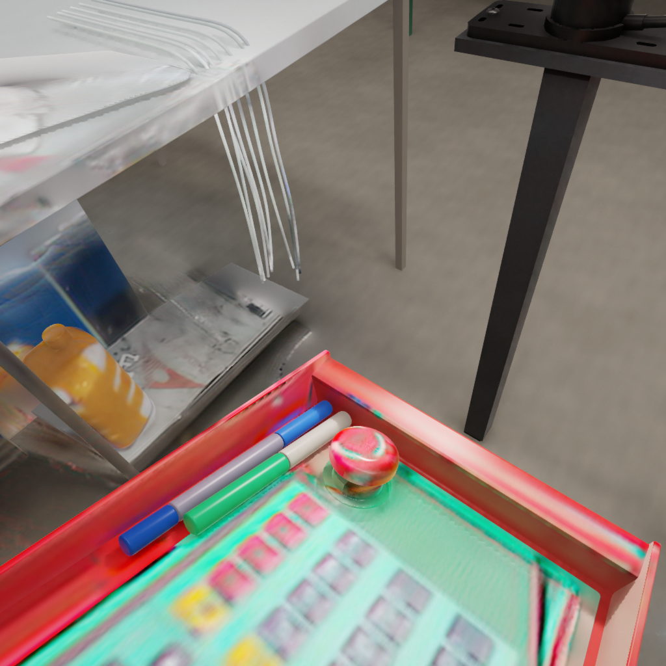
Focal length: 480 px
1. How far does pixel [5, 661] lie from the point of view of this shot?
(1) 4.4 centimeters
(2) 8.4 centimeters
(3) 16.2 centimeters
3
2. Tell me the distance between the camera and the green marker pen at [242, 490].
(1) 42.1 centimeters
(2) 78.0 centimeters
(3) 22.7 centimeters
(4) 12.3 centimeters
3
3. what is distance of the red emergency stop button at [365, 445] to the camera
(1) 53.8 centimeters
(2) 24.6 centimeters
2
4. How far into the scene is pixel [168, 562], counting from the camera?
(1) 20.1 centimeters
(2) 45.8 centimeters
(3) 30.3 centimeters
1
5. Is the gap between the camera and pixel [427, 416] smaller than 60 centimeters?
(1) Yes
(2) No
1
6. What is the distance between the camera and pixel [264, 406]?
(1) 65.5 centimeters
(2) 41.2 centimeters
(3) 16.3 centimeters
(4) 25.9 centimeters
4
7. I want the depth gap: how far behind pixel [330, 664] is pixel [493, 565]?
(1) 5.0 centimeters
(2) 9.5 centimeters
(3) 1.4 centimeters
(4) 2.6 centimeters
1
